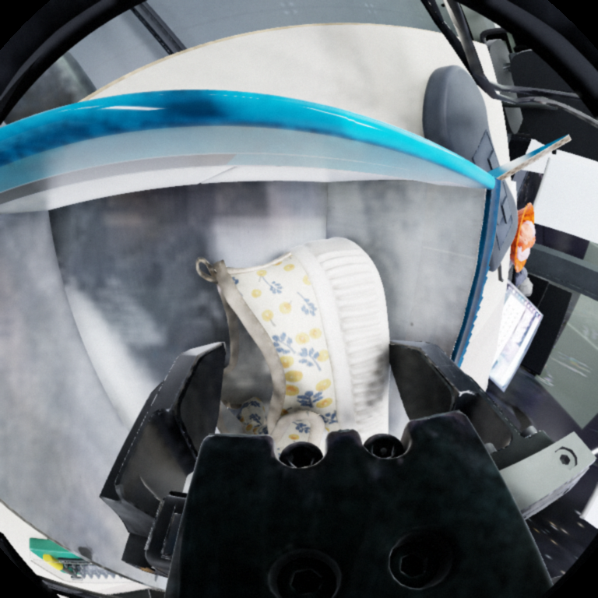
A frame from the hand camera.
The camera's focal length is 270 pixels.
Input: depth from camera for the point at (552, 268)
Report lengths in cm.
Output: 109.3 cm.
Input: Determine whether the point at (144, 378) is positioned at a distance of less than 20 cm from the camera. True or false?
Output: true
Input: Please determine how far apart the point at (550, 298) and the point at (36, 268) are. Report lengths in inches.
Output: ~65.3 in
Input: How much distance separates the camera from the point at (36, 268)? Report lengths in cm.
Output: I'd estimate 6.1 cm.
